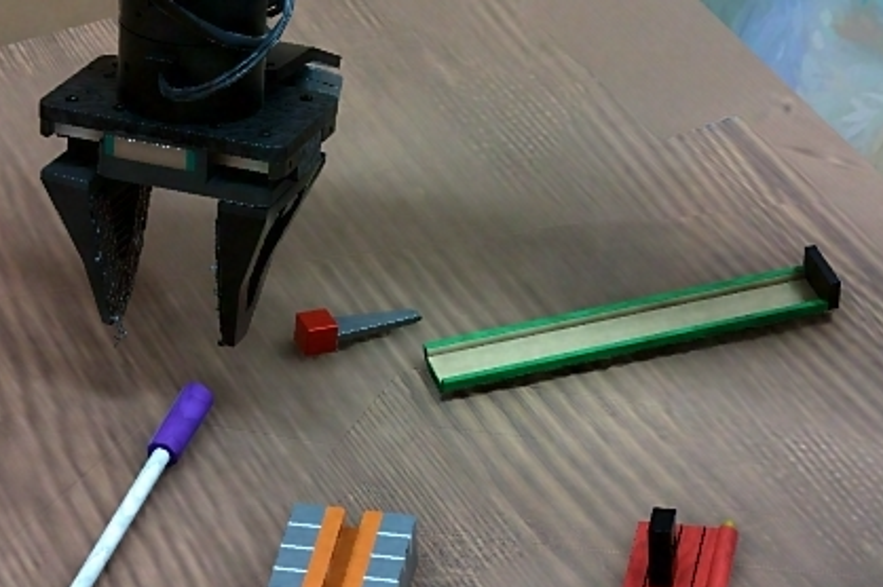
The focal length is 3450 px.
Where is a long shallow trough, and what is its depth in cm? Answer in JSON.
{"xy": [641, 317], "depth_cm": 145.3}
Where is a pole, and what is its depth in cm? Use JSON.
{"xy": [161, 457], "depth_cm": 137.9}
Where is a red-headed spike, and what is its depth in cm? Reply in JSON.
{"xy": [313, 324], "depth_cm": 143.8}
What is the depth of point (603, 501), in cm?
136.8
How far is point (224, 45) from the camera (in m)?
1.290
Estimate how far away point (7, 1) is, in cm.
162.8
